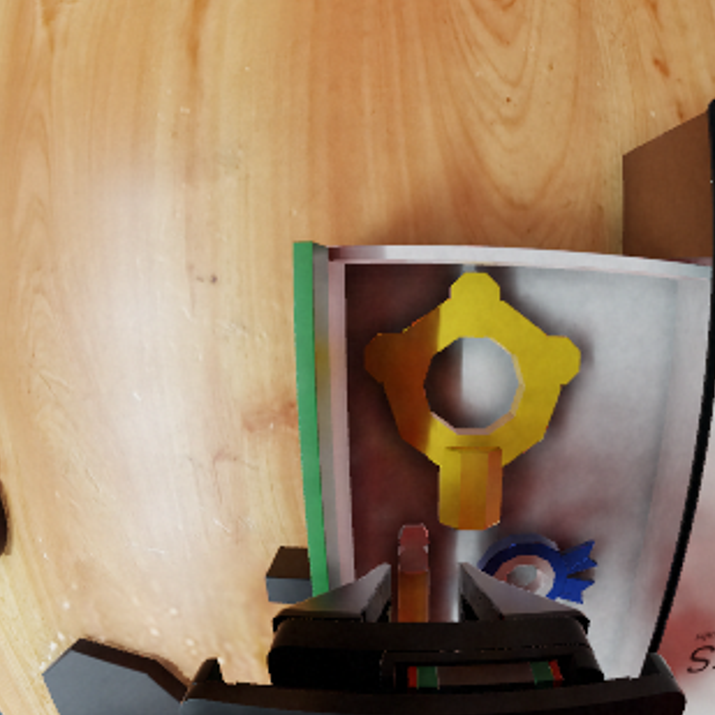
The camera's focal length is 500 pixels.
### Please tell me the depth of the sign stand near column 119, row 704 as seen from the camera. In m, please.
0.219 metres.

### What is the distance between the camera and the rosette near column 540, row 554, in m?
0.171 metres.

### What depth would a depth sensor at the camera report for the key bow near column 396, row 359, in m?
0.161 metres.

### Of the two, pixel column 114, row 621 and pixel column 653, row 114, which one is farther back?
Pixel column 114, row 621.

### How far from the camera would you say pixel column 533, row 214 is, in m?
0.171 metres.

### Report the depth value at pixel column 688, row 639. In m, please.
0.103 metres.

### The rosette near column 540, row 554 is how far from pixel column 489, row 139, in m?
0.157 metres.

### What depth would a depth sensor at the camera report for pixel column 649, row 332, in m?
0.161 metres.

